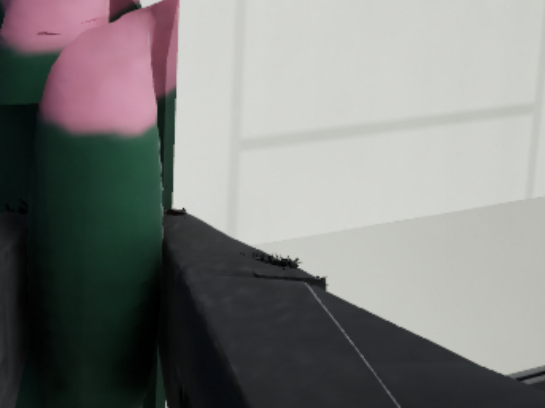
1. Pixel (x=326, y=400) — depth? Round it.
approximately 0.1 m
2. Let me know the depth of pixel (x=529, y=86). Round it.
approximately 2.0 m
3. How far is pixel (x=518, y=223) from where the picture was taken? Round it.
approximately 2.1 m
4. Give the depth of pixel (x=345, y=16) relative to the camera. Round it.
approximately 1.8 m
